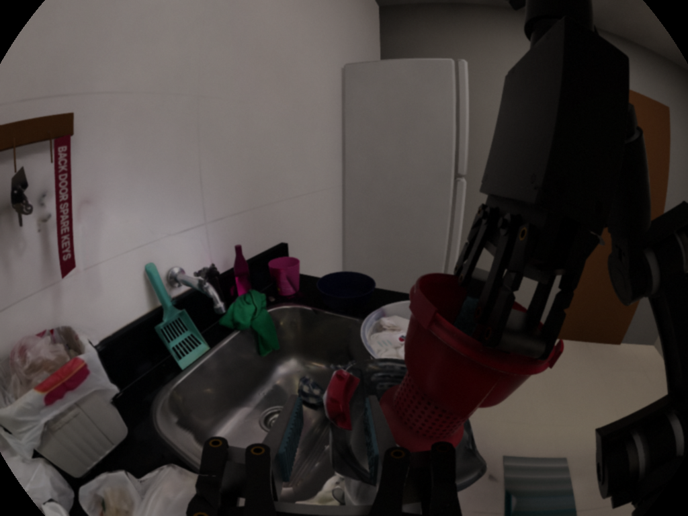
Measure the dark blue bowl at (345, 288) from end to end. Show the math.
Real size: about 14.2 cm
Opposite edges: (319, 291), (373, 291)
Apparent size = 373 - 319 = 54 px
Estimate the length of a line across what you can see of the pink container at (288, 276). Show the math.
Real size: about 8.6 cm
Opposite edges: (270, 276), (299, 276)
Apparent size = 299 - 270 = 29 px
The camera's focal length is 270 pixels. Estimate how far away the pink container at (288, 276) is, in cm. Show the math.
Distance = focal length * real size / apparent size = 270 * 8.6 / 29 = 80.1 cm
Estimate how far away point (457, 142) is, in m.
1.06
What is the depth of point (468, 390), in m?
0.11
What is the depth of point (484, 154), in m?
1.62
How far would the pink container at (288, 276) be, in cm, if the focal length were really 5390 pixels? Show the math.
Distance = focal length * real size / apparent size = 5390 * 8.6 / 29 = 1598.4 cm
